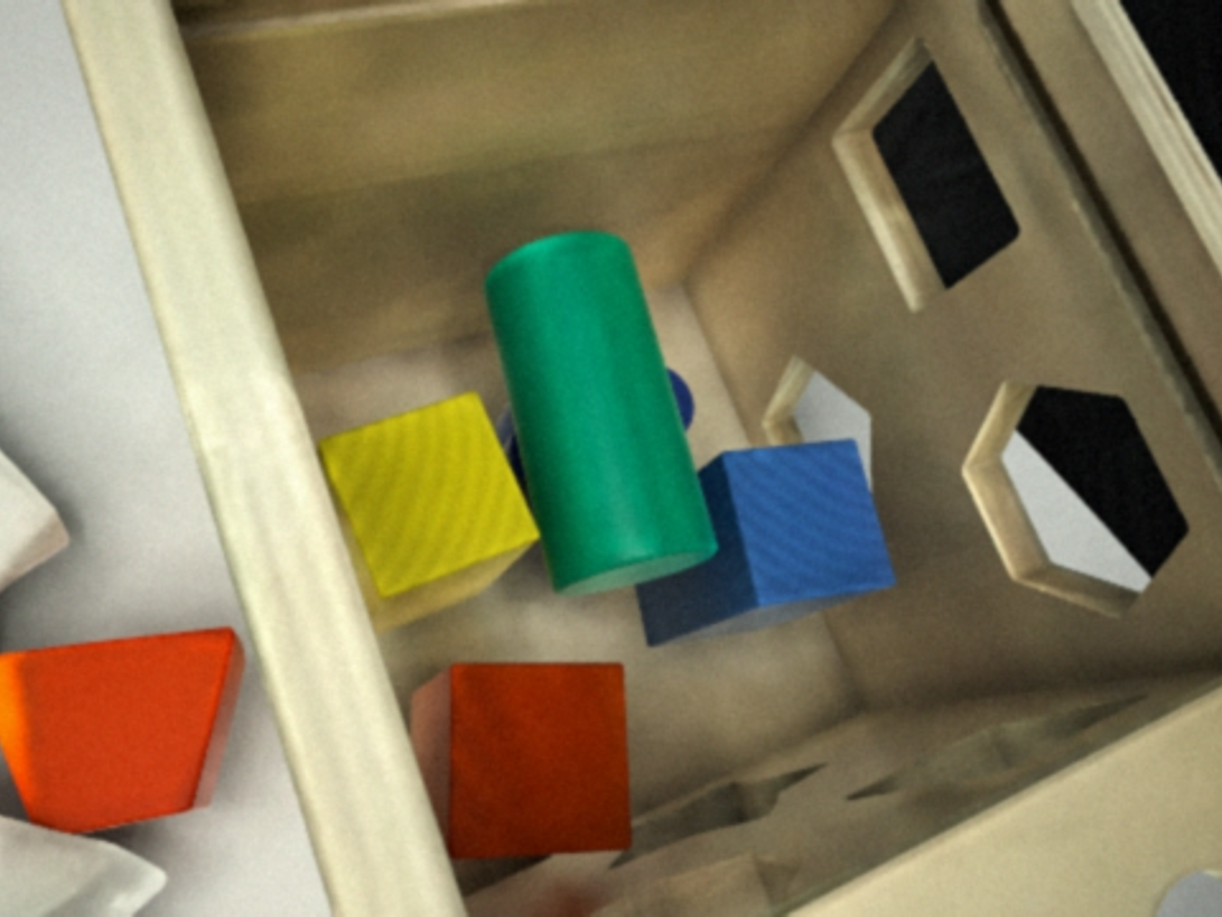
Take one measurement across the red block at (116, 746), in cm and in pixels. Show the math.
Real size ≈ 3.1 cm
Edge pixels: (103, 642), (126, 824)
Apparent size = √((126 − 103)² + (824 − 642)²) = 183 px
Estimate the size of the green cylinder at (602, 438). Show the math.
Real size ≈ 6.4 cm
Edge pixels: (552, 237), (638, 583)
Apparent size = √((638 − 552)² + (583 − 237)²) = 357 px
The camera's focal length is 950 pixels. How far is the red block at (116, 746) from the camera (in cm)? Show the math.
Distance from the camera = focal length × real size ÷ apparent size = 950 × 3.1 ÷ 183 = 16.1 cm
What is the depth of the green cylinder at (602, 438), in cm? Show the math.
Distance from the camera = focal length × real size ÷ apparent size = 950 × 6.4 ÷ 357 = 17.0 cm
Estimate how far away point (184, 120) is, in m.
0.09
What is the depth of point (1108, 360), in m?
0.15
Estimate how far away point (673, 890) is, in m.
0.15
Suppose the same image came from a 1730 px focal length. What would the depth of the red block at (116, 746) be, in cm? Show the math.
Distance from the camera = focal length × real size ÷ apparent size = 1730 × 3.1 ÷ 183 = 29.3 cm
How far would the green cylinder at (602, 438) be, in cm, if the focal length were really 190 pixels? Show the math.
Distance from the camera = focal length × real size ÷ apparent size = 190 × 6.4 ÷ 357 = 3.4 cm
